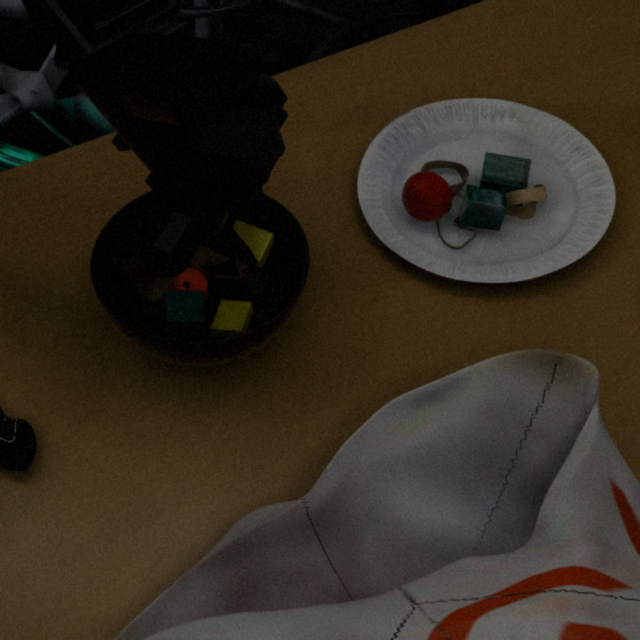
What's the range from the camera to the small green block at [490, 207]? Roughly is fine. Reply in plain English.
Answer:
In this image, the depth of the small green block at [490, 207] is roughly 1.03 meters.
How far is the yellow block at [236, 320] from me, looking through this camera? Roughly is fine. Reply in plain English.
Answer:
Looking through the camera, the yellow block at [236, 320] is about 0.98 meters away.
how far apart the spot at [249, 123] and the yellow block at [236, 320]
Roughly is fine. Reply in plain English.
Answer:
The 3D distance between the spot at [249, 123] and the yellow block at [236, 320] comes to 0.18 meters.
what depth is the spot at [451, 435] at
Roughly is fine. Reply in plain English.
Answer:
From where the picture was taken, the spot at [451, 435] is about 0.84 meters away.
